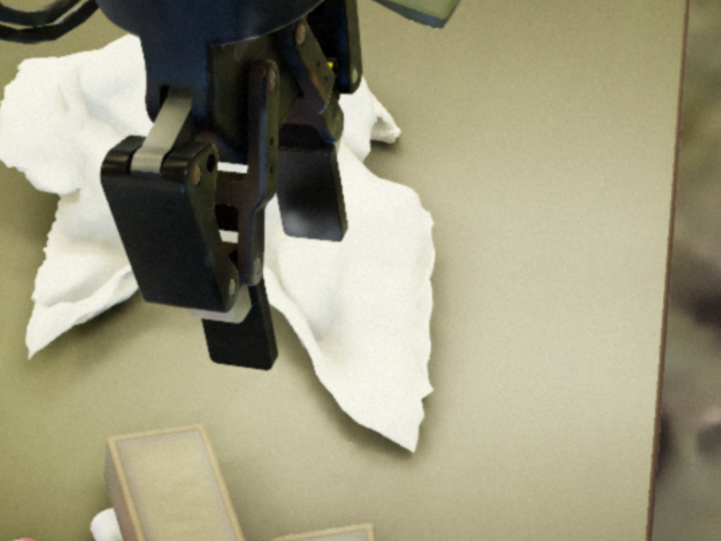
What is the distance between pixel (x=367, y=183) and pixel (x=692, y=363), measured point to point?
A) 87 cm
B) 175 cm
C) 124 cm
A)
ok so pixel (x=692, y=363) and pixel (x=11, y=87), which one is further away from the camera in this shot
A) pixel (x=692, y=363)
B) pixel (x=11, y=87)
A)
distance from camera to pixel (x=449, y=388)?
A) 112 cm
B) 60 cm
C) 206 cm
A)
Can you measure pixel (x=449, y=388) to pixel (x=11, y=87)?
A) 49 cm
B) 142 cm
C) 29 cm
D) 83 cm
C)
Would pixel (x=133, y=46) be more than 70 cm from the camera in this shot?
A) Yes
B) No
A)
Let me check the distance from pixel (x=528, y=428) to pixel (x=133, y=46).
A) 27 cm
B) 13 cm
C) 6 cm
A)
